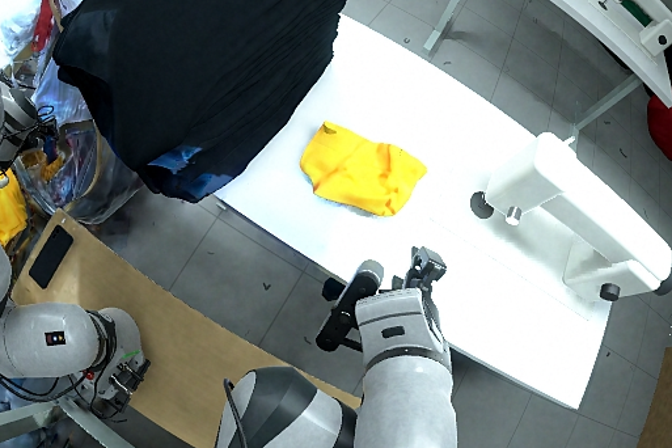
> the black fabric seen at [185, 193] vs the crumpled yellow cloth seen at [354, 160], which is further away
crumpled yellow cloth
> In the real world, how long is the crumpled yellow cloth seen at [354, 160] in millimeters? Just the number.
211
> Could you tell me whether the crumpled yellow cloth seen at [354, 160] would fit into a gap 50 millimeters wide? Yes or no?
No
